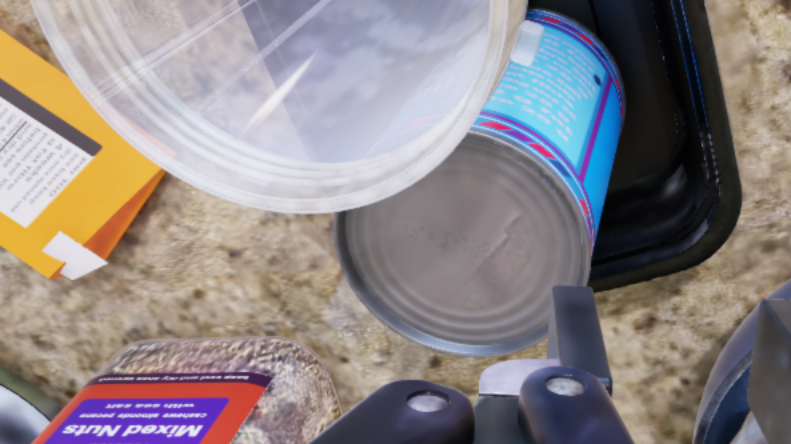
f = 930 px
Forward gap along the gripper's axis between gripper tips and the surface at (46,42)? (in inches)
9.1 inches
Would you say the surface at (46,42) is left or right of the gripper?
Left
